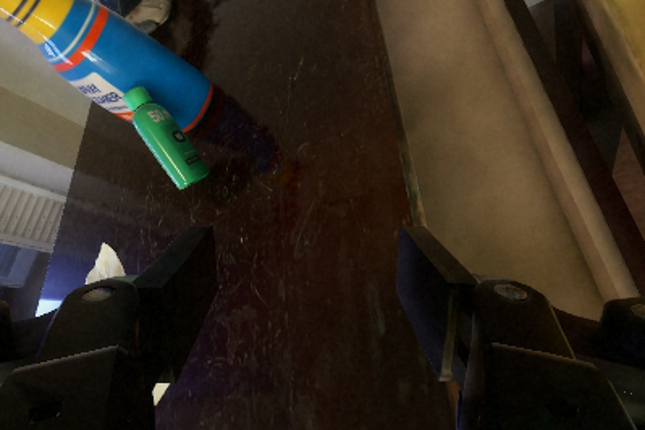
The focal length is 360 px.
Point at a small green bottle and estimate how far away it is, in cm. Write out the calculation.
Location: (167, 131)
Edge pixels: (153, 154), (183, 132)
Span in the image = √((183 − 153)² + (154 − 132)²) = 37 px
Actual span ≈ 3.5 cm
Depth = focal length × actual span / span in the image = 360 × 3.5 / 37 = 34.1 cm
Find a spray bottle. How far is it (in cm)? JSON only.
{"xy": [102, 54], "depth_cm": 30.7}
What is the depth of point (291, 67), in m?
0.341
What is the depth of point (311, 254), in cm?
25.6
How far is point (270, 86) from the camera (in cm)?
34.9
